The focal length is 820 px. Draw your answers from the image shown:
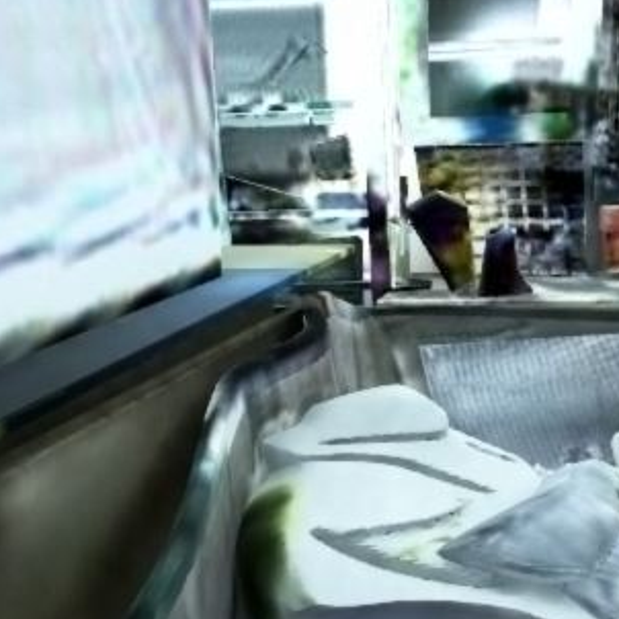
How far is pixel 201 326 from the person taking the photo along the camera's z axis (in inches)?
10.29

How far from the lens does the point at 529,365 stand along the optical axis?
473 mm

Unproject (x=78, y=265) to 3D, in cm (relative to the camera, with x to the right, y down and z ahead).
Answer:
(-6.5, -1.1, 24.9)

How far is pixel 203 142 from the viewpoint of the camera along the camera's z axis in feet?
1.097

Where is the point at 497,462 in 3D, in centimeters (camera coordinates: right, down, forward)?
(7.4, 6.0, 31.1)

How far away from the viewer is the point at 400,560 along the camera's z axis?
217mm

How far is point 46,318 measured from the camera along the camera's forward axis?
0.234m

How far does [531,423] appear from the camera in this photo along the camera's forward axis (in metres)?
0.470

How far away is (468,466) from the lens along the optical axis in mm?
288

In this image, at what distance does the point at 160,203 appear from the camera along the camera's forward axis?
0.299 metres

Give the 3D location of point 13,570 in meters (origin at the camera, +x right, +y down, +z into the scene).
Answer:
(-0.070, 0.063, 0.201)

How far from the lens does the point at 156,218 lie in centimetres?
29.6
